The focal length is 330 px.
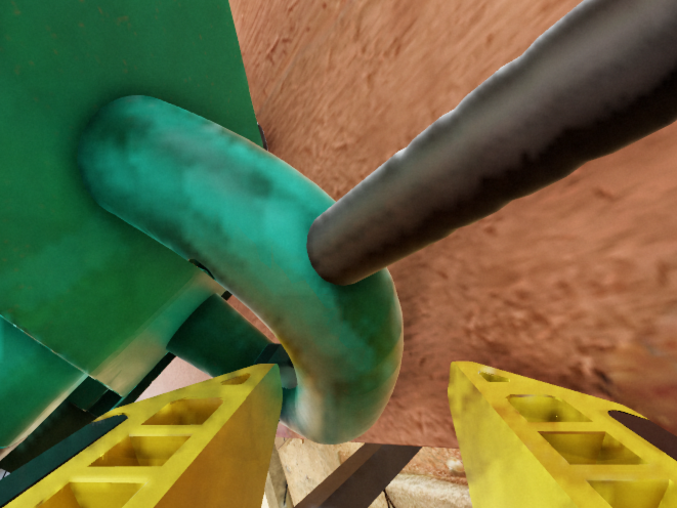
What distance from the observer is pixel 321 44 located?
0.119 meters

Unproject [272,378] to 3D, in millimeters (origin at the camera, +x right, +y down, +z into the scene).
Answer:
(-17, 32, 88)

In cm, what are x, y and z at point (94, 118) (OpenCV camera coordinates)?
(-4.5, -2.5, 6.2)

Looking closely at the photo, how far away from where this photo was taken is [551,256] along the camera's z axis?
0.077 m

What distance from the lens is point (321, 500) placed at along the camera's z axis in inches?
15.60

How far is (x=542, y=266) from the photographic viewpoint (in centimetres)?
7.9

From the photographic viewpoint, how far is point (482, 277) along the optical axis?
0.091m

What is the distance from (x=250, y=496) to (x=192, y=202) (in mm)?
63

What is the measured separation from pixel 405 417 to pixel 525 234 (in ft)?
0.278

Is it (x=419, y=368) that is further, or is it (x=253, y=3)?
(x=253, y=3)

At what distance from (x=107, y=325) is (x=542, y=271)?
0.353 ft

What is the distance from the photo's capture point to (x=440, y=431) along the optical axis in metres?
0.115

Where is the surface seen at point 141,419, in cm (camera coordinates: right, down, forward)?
(-3.6, 3.0, 6.4)

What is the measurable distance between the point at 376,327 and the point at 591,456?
42mm

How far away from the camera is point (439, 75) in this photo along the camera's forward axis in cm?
8.8

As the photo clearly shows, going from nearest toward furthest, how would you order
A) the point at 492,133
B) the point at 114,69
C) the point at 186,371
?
the point at 492,133
the point at 114,69
the point at 186,371

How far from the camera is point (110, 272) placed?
77 mm

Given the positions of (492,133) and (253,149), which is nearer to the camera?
(492,133)

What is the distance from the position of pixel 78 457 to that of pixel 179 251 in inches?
1.35

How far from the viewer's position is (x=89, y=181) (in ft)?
0.210

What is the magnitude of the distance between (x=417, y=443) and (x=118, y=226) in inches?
4.74

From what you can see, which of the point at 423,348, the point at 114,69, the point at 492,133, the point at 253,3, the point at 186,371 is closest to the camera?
the point at 492,133

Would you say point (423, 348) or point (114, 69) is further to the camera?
point (423, 348)
